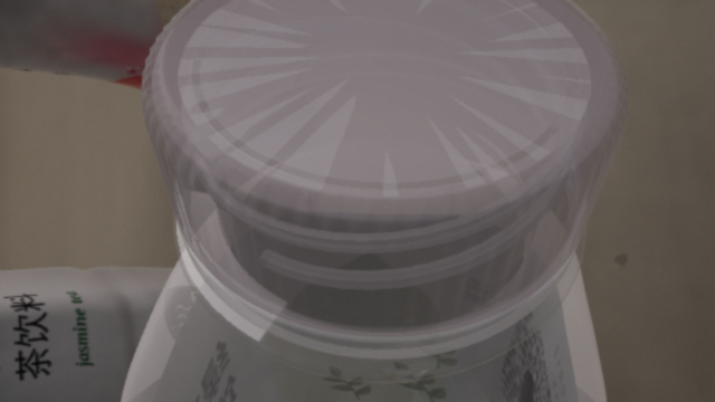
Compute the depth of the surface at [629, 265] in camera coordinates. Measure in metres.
around 0.181 metres
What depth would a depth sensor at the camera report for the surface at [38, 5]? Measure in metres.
around 0.180 metres
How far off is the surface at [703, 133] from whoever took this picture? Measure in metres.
around 0.171 metres
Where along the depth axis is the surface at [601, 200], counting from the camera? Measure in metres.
around 0.188 metres
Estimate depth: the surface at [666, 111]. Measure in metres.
around 0.178 metres
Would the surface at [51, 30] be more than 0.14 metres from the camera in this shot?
yes
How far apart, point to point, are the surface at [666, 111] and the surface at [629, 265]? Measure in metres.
around 0.049 metres
